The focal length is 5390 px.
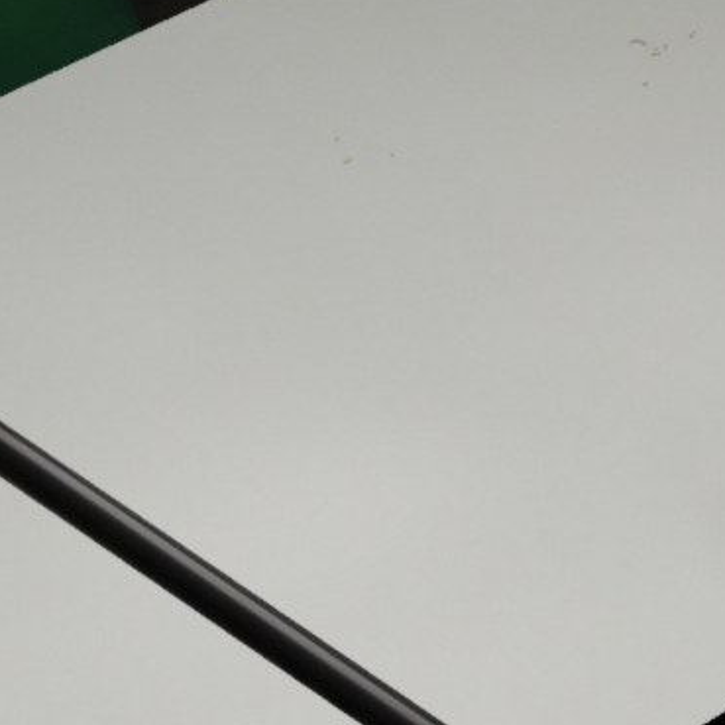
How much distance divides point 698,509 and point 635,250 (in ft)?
0.891

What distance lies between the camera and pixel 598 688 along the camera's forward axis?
265.0 cm

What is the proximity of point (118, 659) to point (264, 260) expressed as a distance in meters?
0.400

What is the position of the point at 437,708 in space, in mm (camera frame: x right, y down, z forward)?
(37, 169, 2641)

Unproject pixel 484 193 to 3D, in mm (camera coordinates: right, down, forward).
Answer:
(70, -97, 3080)

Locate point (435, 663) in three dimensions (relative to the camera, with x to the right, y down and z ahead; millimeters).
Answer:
(36, 149, 2674)

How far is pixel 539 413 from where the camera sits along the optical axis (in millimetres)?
2873

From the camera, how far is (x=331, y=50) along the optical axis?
3238mm

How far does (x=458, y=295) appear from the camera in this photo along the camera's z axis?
2.982 metres

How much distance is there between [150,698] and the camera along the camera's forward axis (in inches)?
104.60

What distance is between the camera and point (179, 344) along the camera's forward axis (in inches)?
116.05

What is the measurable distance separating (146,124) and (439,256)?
238 mm

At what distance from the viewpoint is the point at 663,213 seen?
305.3 cm

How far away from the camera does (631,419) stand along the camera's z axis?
286.4cm

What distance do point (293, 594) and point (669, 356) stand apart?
300 millimetres

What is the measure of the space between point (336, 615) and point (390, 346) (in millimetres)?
264

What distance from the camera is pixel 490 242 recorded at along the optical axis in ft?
9.947

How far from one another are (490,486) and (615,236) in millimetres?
269
